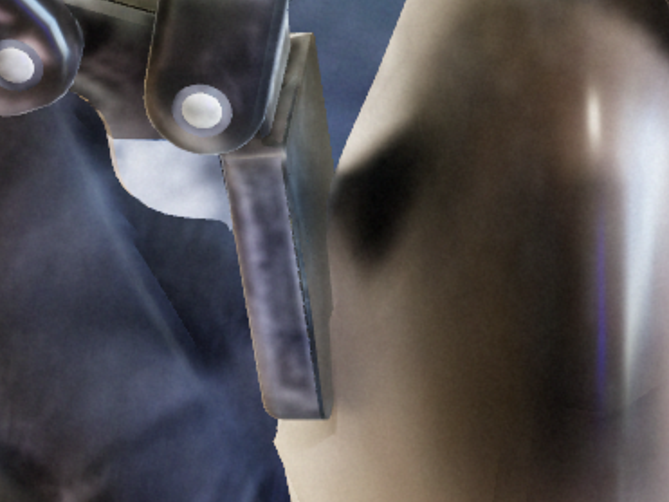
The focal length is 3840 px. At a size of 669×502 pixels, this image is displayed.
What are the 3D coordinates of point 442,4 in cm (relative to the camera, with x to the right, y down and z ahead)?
(1.1, -2.5, 38.6)

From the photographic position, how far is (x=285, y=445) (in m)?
0.428

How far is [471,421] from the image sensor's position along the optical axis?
1.274 feet

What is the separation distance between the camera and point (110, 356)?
26.09 inches

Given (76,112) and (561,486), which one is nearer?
(561,486)

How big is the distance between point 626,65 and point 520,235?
20mm

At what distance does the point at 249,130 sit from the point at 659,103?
0.041m

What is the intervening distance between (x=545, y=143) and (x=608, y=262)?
1.3cm

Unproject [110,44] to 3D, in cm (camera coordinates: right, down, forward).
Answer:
(-2.2, -2.1, 38.4)

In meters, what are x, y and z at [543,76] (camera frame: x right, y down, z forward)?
(0.020, -0.017, 0.371)

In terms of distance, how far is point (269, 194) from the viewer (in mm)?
389

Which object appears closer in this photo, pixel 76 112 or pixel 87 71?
pixel 87 71

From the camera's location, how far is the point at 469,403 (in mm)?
388

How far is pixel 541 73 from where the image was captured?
0.371 meters

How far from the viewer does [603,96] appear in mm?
369

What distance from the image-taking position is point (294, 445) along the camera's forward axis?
0.426 meters

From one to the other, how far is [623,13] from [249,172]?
0.140 ft

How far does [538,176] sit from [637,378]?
2.3 cm

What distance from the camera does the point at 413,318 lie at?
394mm

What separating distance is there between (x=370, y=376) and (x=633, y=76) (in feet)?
0.170
